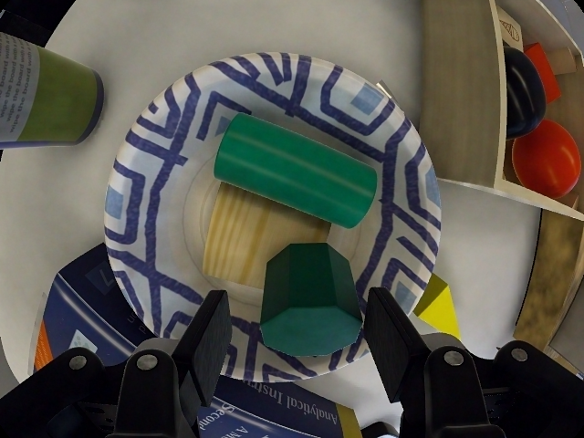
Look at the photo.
**Question:** please estimate depth for the green octagonal block at pixel (x=299, y=304)
Give it in metres.
**Answer:** 0.080

**Question:** please estimate depth for the green cylinder block at pixel (x=326, y=175)
Give it in metres.
**Answer:** 0.086

**Question:** How far is the point at (x=370, y=425) from me, looking through this camera in metres?
**Answer:** 0.183

**Question:** The point at (x=46, y=336) — depth in metres?
**Answer:** 0.080

**Question:** Which is the more distant of the point at (x=448, y=128) and the point at (x=286, y=415)?
**Answer:** point at (x=286, y=415)

**Question:** How far away does the point at (x=287, y=346) sit from the point where this was shot in metres?
**Answer:** 0.094

